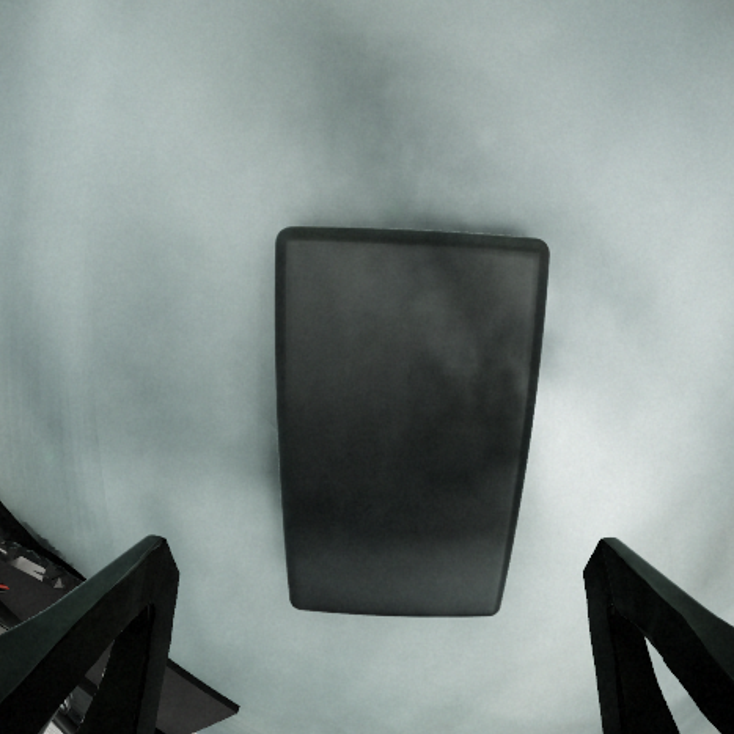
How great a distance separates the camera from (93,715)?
6.9 centimetres

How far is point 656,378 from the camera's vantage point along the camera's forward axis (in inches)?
5.22

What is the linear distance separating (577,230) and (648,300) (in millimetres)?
32

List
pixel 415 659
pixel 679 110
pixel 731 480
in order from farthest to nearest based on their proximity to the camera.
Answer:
pixel 415 659
pixel 731 480
pixel 679 110

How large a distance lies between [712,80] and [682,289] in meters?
0.072

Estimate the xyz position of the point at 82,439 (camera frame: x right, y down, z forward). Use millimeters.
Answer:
(-103, 27, 152)

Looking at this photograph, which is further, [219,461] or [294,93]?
[219,461]

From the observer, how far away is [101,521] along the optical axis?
0.160m

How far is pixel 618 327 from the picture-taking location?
130 millimetres

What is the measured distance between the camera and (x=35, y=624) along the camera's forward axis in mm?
56

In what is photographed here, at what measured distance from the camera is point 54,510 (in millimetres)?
162

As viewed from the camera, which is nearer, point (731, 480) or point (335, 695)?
point (731, 480)

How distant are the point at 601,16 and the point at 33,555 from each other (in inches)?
11.12

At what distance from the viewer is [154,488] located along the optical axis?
0.154 metres

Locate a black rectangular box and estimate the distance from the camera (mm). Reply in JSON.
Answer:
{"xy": [359, 412], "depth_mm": 121}

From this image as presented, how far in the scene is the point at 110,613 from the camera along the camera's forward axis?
2.67 inches

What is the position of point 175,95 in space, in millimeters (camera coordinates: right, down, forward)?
(-59, -81, 121)
